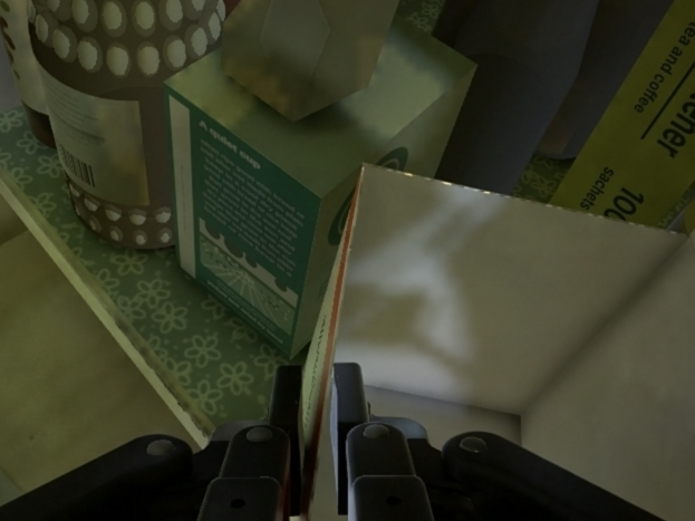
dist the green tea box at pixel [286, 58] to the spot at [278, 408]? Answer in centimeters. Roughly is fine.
The distance is about 12 cm.
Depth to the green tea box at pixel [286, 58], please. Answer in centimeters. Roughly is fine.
Looks like 22 cm.
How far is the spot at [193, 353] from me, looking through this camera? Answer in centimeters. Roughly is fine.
Close to 29 cm.
